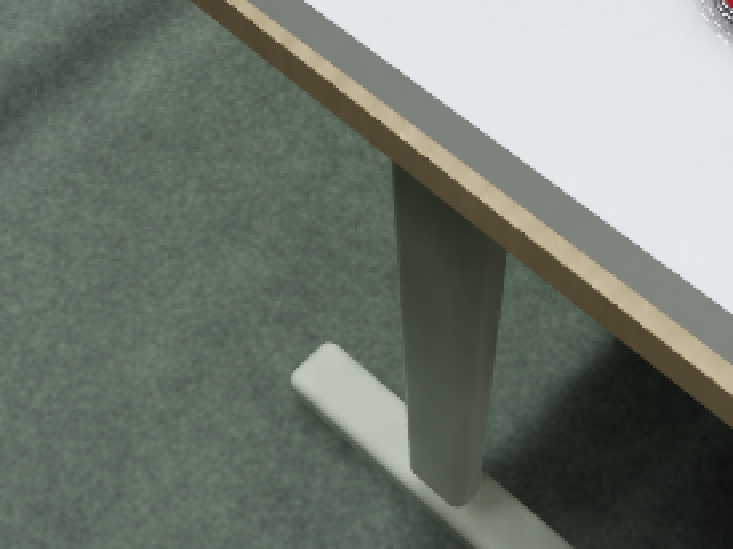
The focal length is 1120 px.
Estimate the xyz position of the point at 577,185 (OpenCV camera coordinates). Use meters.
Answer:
(0.062, -0.026, 0.321)

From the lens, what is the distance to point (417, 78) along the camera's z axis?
34.3cm

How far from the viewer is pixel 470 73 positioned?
0.34m

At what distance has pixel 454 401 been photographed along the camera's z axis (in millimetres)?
763

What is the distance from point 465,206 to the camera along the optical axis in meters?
0.36

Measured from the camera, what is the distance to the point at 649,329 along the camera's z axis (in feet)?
1.06

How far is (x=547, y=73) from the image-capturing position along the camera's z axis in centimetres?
34.2

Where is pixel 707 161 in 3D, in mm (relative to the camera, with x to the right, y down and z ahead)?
(101, -33, 324)

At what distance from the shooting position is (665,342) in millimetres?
322

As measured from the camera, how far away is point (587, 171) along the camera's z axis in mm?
323

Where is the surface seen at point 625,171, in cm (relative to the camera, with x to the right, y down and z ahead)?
(7.6, -3.0, 32.3)

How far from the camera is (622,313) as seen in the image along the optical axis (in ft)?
1.08
